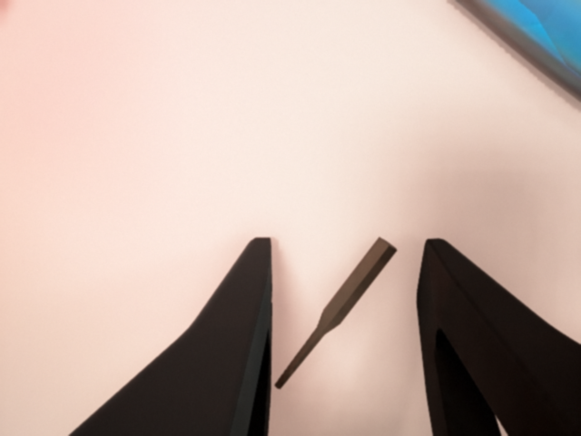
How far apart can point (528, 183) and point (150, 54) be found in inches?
2.61

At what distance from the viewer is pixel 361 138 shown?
4.22 inches

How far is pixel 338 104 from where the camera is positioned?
0.349 ft

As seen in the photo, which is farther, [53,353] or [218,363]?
[53,353]

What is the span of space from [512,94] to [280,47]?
0.039 metres

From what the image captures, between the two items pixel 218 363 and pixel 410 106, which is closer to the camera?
pixel 218 363

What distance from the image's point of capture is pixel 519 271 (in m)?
0.111

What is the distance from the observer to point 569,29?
0.297ft

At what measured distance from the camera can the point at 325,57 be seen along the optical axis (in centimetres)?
10.5

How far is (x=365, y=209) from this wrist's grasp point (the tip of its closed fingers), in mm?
10

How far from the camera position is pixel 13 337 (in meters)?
0.114

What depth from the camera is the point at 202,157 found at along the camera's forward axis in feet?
0.355

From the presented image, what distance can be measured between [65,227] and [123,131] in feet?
0.064

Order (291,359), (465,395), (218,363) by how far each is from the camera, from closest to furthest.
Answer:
1. (218,363)
2. (465,395)
3. (291,359)

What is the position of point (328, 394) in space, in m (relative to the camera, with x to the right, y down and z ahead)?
(0.007, 0.032, 0.116)

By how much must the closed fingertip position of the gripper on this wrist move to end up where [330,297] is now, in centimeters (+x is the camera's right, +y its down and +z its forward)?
(-0.2, 0.6, 0.3)

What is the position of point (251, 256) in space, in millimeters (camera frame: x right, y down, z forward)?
(-6, 6, 95)

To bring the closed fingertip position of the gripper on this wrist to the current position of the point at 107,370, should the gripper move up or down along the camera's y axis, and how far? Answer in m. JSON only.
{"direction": "down", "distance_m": 0.019}

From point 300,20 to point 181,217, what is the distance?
38 millimetres

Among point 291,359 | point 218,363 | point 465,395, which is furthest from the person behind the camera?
point 291,359

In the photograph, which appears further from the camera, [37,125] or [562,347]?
[37,125]

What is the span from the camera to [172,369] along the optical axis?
6.4 centimetres

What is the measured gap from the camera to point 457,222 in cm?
11.0

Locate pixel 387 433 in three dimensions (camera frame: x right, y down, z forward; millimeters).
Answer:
(18, 39, 117)

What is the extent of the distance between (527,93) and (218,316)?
0.212 feet

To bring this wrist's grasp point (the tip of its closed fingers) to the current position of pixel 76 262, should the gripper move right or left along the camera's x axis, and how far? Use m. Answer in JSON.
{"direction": "left", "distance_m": 0.046}
